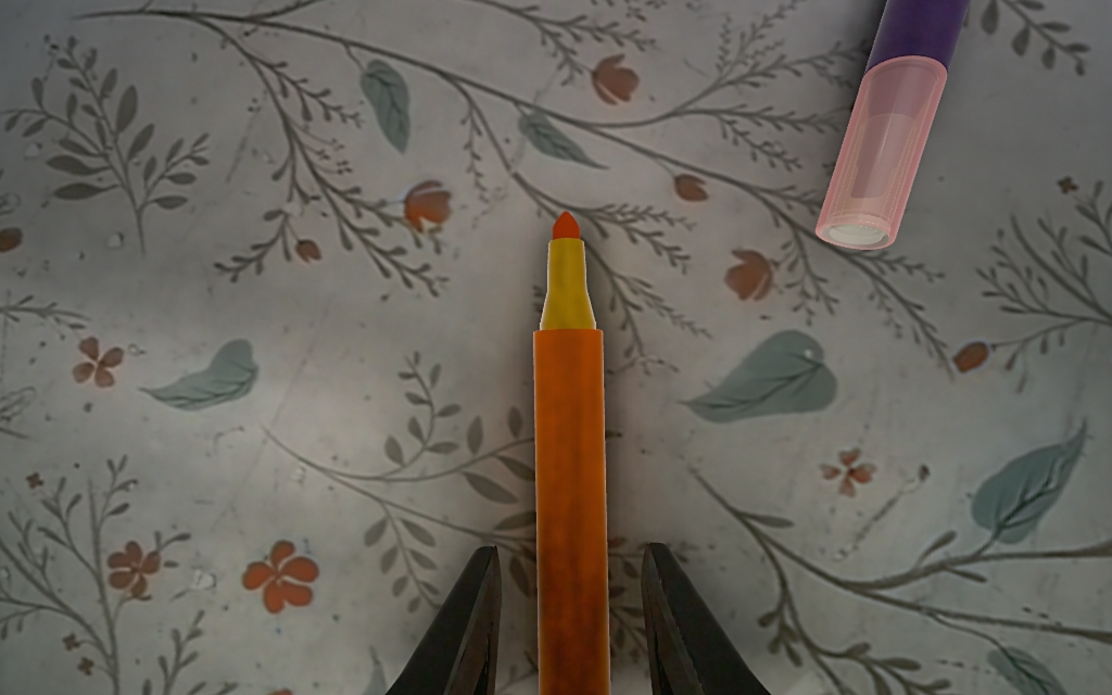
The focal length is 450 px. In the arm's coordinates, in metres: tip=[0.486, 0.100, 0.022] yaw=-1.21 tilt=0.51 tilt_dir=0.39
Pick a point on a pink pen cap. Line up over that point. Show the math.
Pink pen cap: pixel (886, 153)
Where the gripper would land: (571, 556)
Offset right in the image ≈ 0.063 m
Offset up in the image ≈ 0.084 m
Image right, in the arm's axes = (cos(yaw), sin(yaw)) = (cos(-1.21), sin(-1.21)) = (0.353, -0.936)
Image up, in the arm's axes = (-sin(yaw), cos(yaw)) = (0.936, 0.353)
Move = offset right × image right + offset up × image up = 0.063 × (0.353, -0.936) + 0.084 × (0.936, 0.353) = (0.101, -0.029) m
Target = tip + move = (0.486, 0.100) + (0.101, -0.029) = (0.587, 0.071) m
Length of the move = √(0.101² + (-0.029)²) = 0.105 m
Lined up before the move (within 0.02 m)? 0.105 ≥ 0.02, so no
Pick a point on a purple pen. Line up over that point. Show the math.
Purple pen: pixel (929, 38)
Where the gripper would land: (571, 556)
Offset right in the image ≈ 0.071 m
Offset up in the image ≈ 0.107 m
Image right, in the arm's axes = (cos(yaw), sin(yaw)) = (cos(-1.21), sin(-1.21)) = (0.353, -0.936)
Image up, in the arm's axes = (-sin(yaw), cos(yaw)) = (0.936, 0.353)
Move = offset right × image right + offset up × image up = 0.071 × (0.353, -0.936) + 0.107 × (0.936, 0.353) = (0.125, -0.029) m
Target = tip + move = (0.486, 0.100) + (0.125, -0.029) = (0.611, 0.071) m
Length of the move = √(0.125² + (-0.029)²) = 0.128 m
Lined up before the move (within 0.02 m)? 0.128 ≥ 0.02, so no
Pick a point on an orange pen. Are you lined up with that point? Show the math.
Orange pen: pixel (581, 380)
Where the gripper would land: (571, 556)
Offset right in the image ≈ 0.002 m
Offset up in the image ≈ 0.040 m
Image right, in the arm's axes = (cos(yaw), sin(yaw)) = (cos(-1.21), sin(-1.21)) = (0.353, -0.936)
Image up, in the arm's axes = (-sin(yaw), cos(yaw)) = (0.936, 0.353)
Move = offset right × image right + offset up × image up = 0.002 × (0.353, -0.936) + 0.040 × (0.936, 0.353) = (0.038, 0.012) m
Target = tip + move = (0.486, 0.100) + (0.038, 0.012) = (0.524, 0.112) m
Length of the move = √(0.038² + 0.012²) = 0.040 m
Lined up (within 0.02 m)? 0.040 ≥ 0.02, so no
